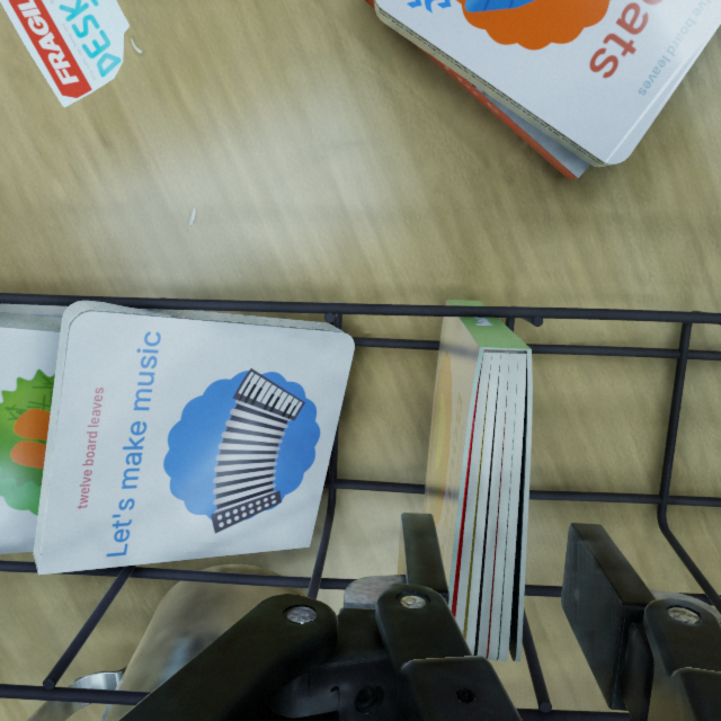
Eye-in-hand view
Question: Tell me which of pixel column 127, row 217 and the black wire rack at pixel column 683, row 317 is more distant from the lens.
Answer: Pixel column 127, row 217.

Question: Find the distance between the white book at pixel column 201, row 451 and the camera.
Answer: 9.7 inches.

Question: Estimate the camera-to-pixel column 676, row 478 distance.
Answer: 11.3 inches.

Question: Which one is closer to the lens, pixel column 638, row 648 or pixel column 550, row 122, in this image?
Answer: Pixel column 638, row 648.

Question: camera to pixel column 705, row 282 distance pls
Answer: 10.7 inches.

